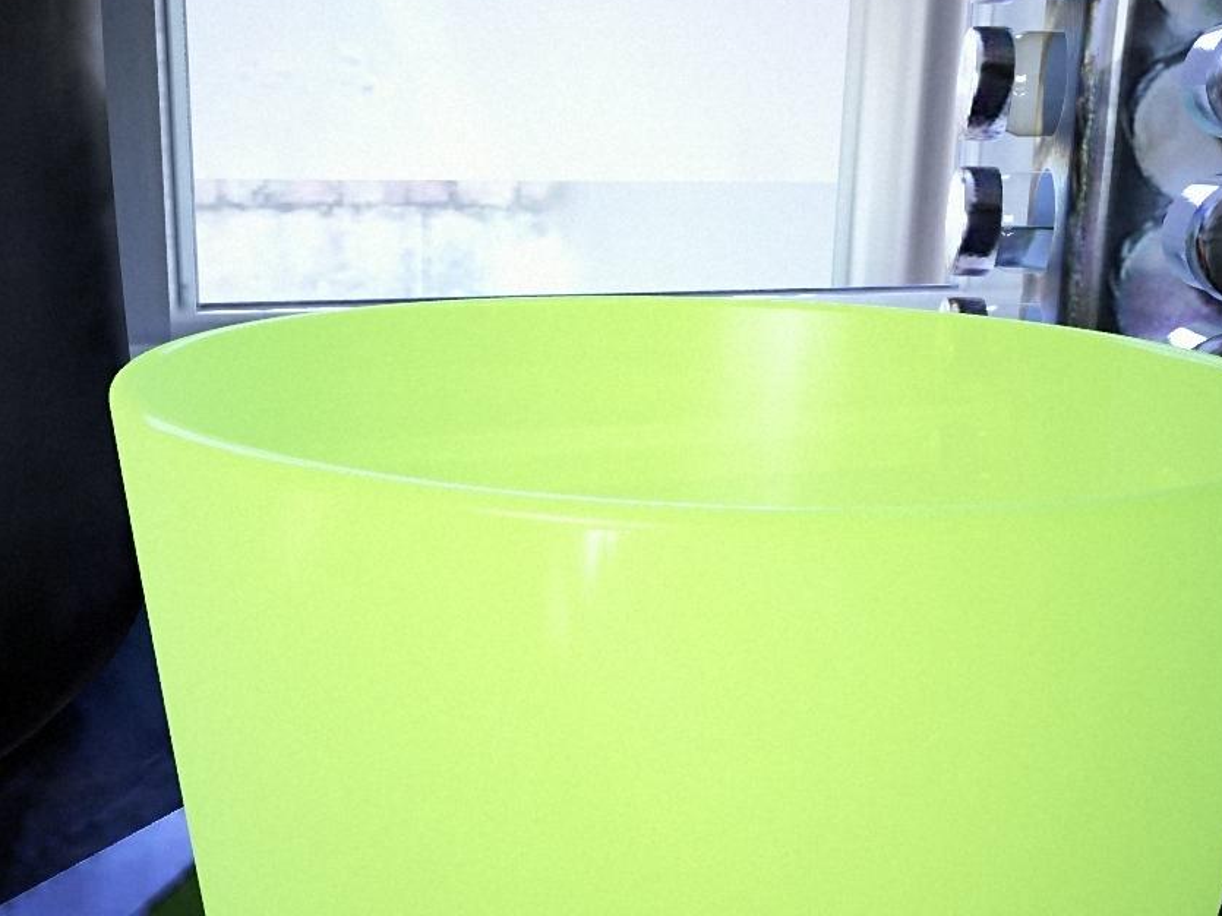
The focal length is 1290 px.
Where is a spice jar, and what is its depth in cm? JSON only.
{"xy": [1051, 53], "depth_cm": 51.6}
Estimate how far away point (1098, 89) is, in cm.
48.6
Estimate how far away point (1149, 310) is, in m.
0.498
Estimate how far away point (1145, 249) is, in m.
0.493
